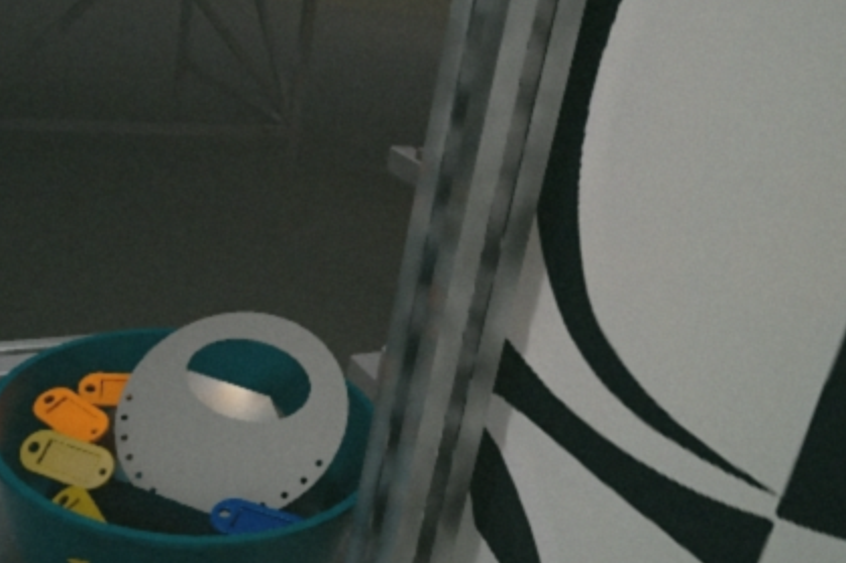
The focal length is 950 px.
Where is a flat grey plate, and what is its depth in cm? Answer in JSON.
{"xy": [249, 455], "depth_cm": 42.0}
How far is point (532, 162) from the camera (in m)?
0.30
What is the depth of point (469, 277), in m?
0.31
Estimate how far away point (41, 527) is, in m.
0.36
